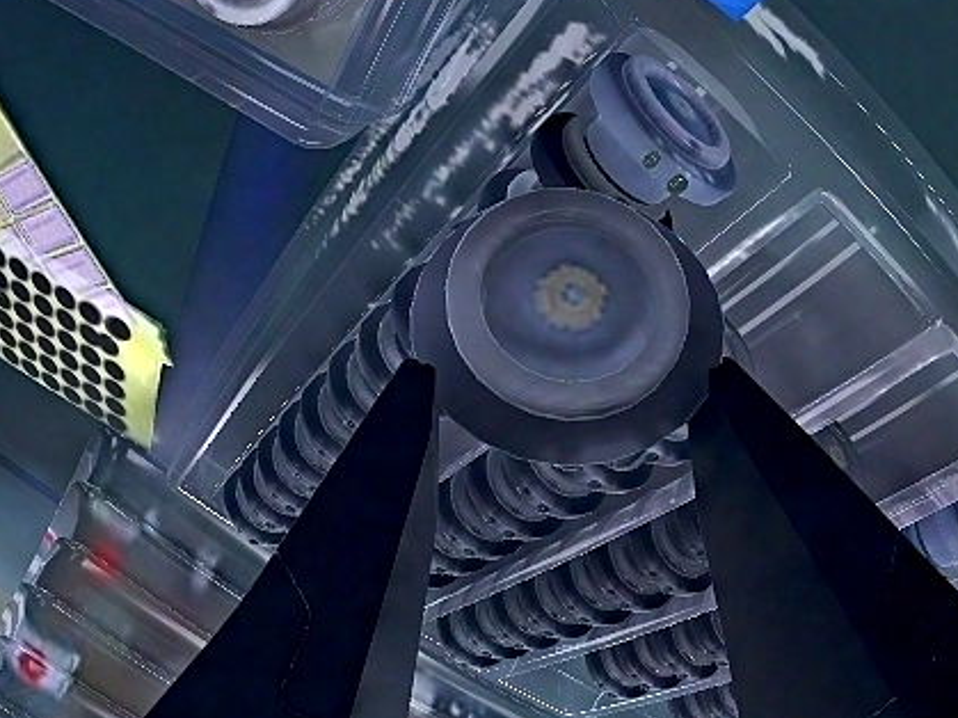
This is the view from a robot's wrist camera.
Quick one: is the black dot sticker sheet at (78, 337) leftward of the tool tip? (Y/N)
Y
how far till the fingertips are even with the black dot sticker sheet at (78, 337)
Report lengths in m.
0.155
